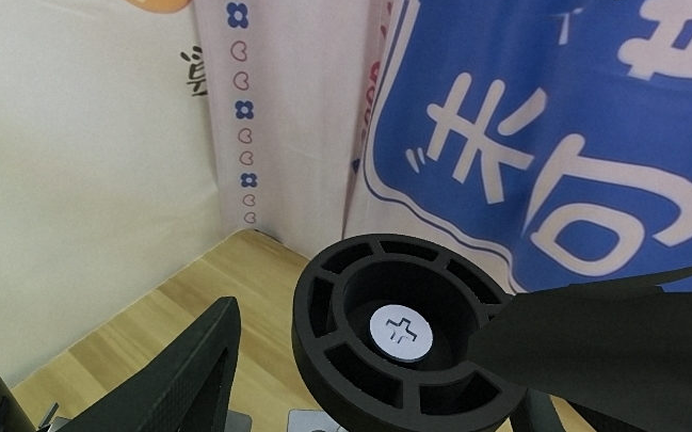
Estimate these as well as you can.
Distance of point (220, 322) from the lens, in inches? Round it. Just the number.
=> 3
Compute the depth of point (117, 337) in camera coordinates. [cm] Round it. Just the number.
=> 48
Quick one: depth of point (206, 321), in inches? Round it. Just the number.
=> 3
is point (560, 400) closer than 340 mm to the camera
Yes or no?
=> No
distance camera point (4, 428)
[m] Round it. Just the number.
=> 0.14
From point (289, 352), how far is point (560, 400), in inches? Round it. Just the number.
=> 15
